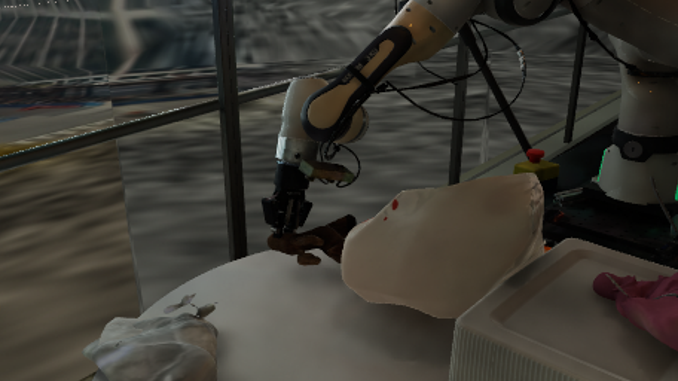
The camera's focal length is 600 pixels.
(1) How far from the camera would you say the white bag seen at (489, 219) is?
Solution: approx. 92.8 centimetres
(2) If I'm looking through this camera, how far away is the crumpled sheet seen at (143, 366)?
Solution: approx. 93.2 centimetres
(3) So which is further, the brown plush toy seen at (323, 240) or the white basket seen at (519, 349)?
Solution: the brown plush toy
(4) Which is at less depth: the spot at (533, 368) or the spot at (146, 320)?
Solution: the spot at (533, 368)
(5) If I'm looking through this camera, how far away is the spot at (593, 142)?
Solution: approx. 190.3 centimetres
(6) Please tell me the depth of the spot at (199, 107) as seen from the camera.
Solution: approx. 186.3 centimetres
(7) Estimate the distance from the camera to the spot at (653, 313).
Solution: approx. 79.4 centimetres
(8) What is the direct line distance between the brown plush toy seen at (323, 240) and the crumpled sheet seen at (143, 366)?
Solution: approx. 45.9 centimetres
